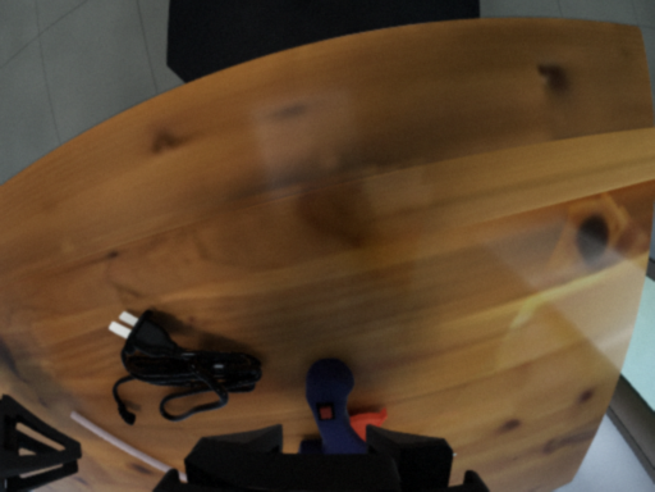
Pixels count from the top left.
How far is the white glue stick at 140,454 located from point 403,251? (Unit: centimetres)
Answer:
roughly 29.1 centimetres
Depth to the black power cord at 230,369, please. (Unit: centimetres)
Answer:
roughly 17.5 centimetres
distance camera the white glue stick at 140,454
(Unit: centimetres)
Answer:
roughly 23.9 centimetres
